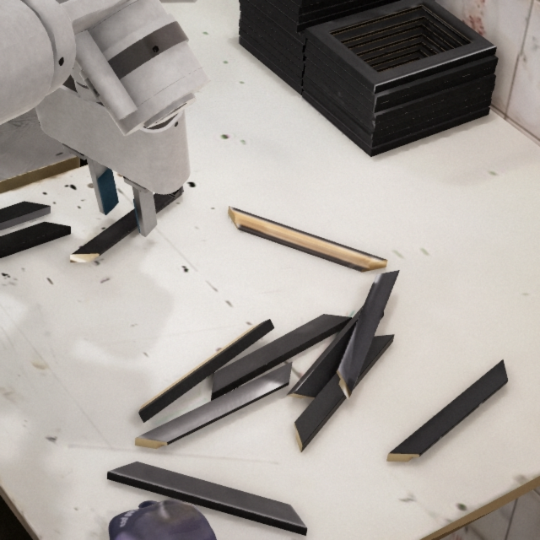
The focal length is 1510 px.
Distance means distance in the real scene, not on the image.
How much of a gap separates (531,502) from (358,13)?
0.657 meters

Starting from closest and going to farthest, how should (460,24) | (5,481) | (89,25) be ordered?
(89,25)
(5,481)
(460,24)

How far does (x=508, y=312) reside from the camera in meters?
1.444

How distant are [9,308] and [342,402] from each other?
31.7cm

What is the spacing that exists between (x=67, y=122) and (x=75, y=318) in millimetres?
178

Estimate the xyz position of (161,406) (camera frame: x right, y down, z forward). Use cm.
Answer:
(-9.2, 11.6, 128.3)

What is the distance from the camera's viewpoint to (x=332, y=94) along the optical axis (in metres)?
1.634

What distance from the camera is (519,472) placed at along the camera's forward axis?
1.290 meters

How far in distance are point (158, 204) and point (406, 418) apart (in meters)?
0.349

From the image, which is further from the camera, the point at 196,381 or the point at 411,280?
the point at 411,280

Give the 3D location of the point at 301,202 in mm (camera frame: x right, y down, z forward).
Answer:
(32, -69, 1540)

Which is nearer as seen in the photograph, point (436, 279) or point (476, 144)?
point (436, 279)

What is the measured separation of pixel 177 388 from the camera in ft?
4.253

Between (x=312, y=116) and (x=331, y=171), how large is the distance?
0.335 feet

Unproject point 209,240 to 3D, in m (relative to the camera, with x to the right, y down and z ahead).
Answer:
(-0.059, -0.029, 1.480)

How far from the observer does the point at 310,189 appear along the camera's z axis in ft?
5.112

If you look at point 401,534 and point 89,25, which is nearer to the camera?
point 89,25

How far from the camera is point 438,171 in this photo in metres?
1.603

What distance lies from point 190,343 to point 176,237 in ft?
0.493

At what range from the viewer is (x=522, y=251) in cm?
151.6

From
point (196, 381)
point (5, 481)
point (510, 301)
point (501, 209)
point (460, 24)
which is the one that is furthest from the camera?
point (460, 24)

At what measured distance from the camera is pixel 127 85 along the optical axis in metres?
0.917

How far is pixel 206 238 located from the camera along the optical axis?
1482 mm
